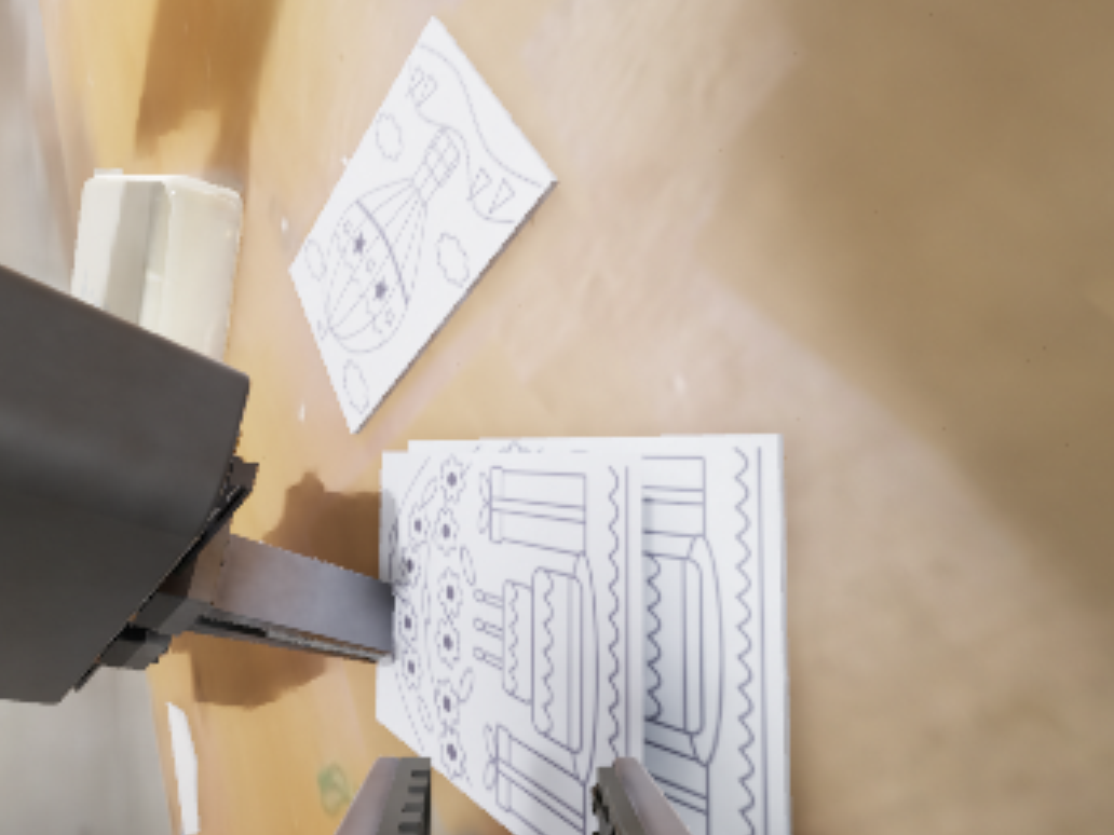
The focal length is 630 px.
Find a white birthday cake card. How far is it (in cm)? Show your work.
Pixel: (555, 542)
Endpoints: (510, 453), (510, 830)
Apparent size = 830 - 453 = 377 px
Physical size ≈ 9.4 cm
Depth = focal length × physical size / apparent size = 630 × 9.4 / 377 = 15.7 cm
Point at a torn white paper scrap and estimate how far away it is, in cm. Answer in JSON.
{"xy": [189, 817], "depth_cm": 33.3}
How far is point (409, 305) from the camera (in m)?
0.219
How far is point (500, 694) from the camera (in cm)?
16.2
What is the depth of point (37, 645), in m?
0.160
